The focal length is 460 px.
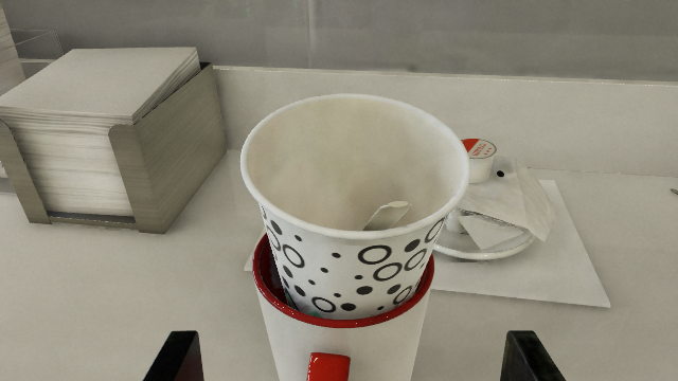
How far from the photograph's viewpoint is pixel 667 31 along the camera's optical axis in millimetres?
431

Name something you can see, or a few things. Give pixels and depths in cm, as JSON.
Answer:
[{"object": "napkin holder", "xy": [181, 163], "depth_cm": 44.3}, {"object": "spoon", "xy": [391, 216], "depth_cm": 14.1}, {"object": "crumpled napkin", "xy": [527, 212], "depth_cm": 35.4}]

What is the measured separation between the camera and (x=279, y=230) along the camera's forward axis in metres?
0.170

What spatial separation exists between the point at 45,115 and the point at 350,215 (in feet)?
0.961

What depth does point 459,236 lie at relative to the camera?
401 mm

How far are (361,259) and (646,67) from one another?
43.9 centimetres

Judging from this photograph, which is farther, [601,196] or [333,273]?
[601,196]

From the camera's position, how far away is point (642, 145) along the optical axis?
0.482 m

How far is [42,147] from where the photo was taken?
0.400 meters

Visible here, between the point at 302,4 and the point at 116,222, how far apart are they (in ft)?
0.923

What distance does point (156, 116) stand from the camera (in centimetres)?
39.3

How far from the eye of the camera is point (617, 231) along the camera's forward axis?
41.7 cm

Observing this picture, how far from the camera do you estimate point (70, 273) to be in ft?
1.245

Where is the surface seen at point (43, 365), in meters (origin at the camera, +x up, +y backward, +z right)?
(-0.117, -0.305, -0.197)

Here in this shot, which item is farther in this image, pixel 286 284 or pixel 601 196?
pixel 601 196

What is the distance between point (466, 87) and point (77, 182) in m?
0.389

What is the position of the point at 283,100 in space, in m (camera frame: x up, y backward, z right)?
(0.102, -0.515, -0.063)

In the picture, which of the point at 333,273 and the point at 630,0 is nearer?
the point at 333,273
